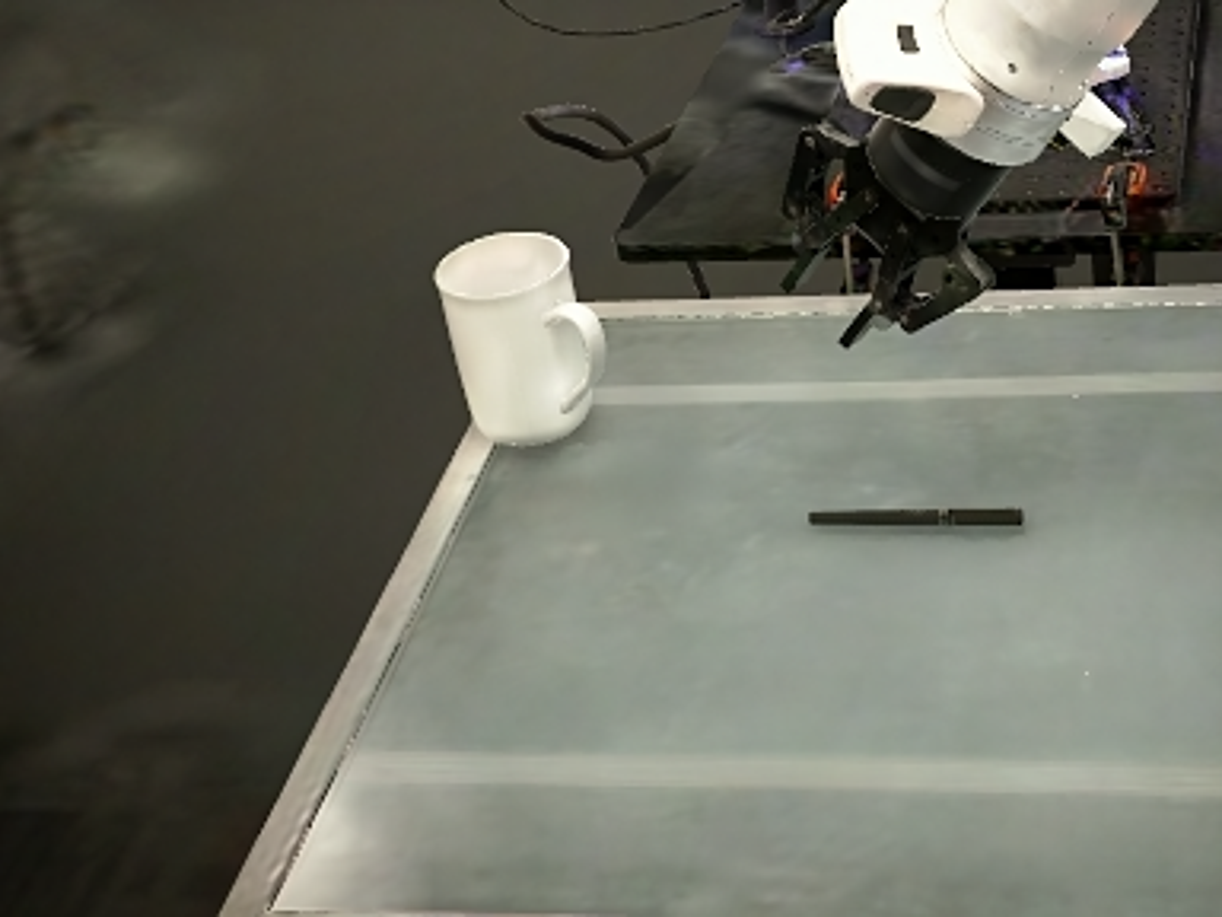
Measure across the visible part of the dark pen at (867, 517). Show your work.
Actual span ≈ 8.2 cm
Endpoints: (808, 517), (938, 517)
Apparent span = 938 - 808 = 130 px
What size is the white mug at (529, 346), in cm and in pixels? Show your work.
Actual span ≈ 14.6 cm
Endpoints: (501, 233), (553, 442)
Apparent span = sqrt((553 - 501)^2 + (442 - 233)^2) = 215 px
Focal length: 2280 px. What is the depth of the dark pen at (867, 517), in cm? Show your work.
Depth = focal length * actual span / apparent span = 2280 * 8.2 / 130 = 143.8 cm
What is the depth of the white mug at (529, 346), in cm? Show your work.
Depth = focal length * actual span / apparent span = 2280 * 14.6 / 215 = 154.8 cm
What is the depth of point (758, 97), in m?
2.029
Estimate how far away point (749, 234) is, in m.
1.804
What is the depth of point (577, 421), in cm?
154.0
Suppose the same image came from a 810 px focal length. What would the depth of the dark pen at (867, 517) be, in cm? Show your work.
Depth = focal length * actual span / apparent span = 810 * 8.2 / 130 = 51.1 cm
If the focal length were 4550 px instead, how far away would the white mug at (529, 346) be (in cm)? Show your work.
Depth = focal length * actual span / apparent span = 4550 * 14.6 / 215 = 309.0 cm
